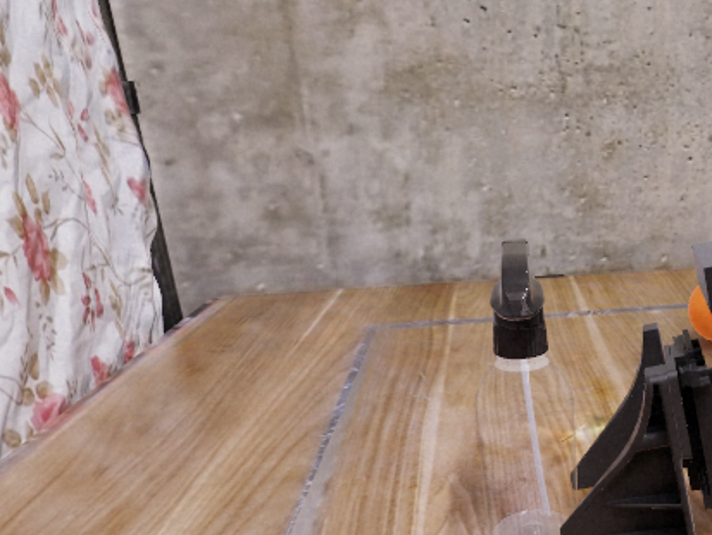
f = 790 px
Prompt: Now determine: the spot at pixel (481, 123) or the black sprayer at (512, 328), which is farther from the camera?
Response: the spot at pixel (481, 123)

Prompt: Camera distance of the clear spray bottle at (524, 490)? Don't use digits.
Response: forty-five centimetres

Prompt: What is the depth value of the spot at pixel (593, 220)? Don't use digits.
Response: one hundred eighteen centimetres

